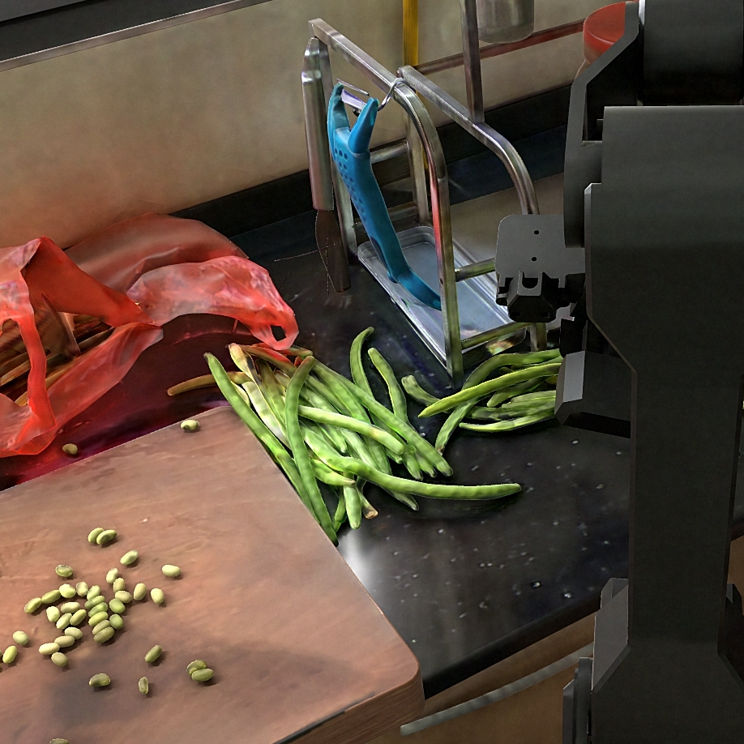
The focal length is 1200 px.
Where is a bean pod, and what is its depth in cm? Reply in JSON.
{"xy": [308, 435], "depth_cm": 85.2}
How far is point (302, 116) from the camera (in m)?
1.10
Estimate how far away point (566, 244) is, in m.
0.39
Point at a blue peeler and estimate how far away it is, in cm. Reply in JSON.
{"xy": [346, 138], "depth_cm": 83.9}
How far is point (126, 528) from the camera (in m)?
0.78
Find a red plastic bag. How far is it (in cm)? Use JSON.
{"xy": [124, 270], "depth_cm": 92.6}
